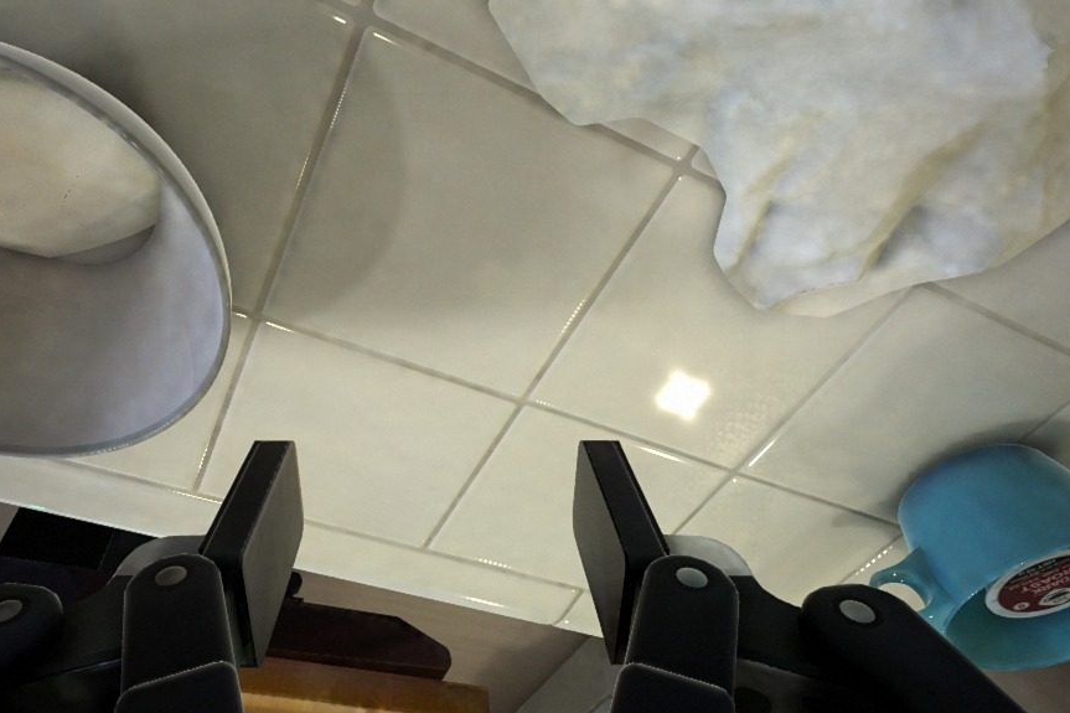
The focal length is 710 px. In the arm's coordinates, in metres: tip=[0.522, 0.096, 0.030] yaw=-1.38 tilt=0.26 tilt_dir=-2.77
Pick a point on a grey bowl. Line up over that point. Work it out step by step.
Grey bowl: pixel (155, 344)
Spot straight below the gripper: (427, 208)
Error right in the picture: about -0.090 m
Error up in the picture: about -0.030 m
Picture right, in the arm's axes = (cos(yaw), sin(yaw)) = (cos(-1.38), sin(-1.38)) = (0.190, -0.982)
Picture up, in the arm's axes = (-sin(yaw), cos(yaw)) = (0.982, 0.190)
Move = error right * picture right + error up * picture up = -0.090 * (0.190, -0.982) + (-0.030) * (0.982, 0.190) = (-0.047, 0.083) m
Goal = tip + move = (0.522, 0.096) + (-0.047, 0.083) = (0.475, 0.179) m
Length of the move = sqrt((-0.047)^2 + 0.083^2) = 0.095 m
Lined up before the move (within 0.02 m)? 0.095 >= 0.02, so no
